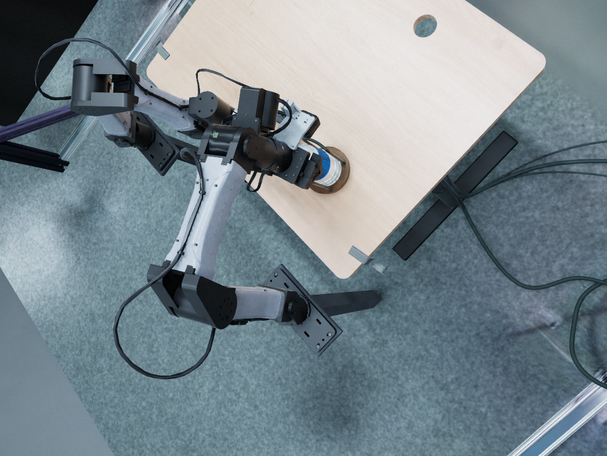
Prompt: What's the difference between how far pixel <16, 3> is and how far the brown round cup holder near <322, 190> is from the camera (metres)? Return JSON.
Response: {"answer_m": 1.00}

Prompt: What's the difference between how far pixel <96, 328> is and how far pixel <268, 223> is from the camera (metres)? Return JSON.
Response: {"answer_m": 0.31}

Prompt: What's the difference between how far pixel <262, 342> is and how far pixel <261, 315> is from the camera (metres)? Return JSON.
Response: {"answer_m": 0.92}

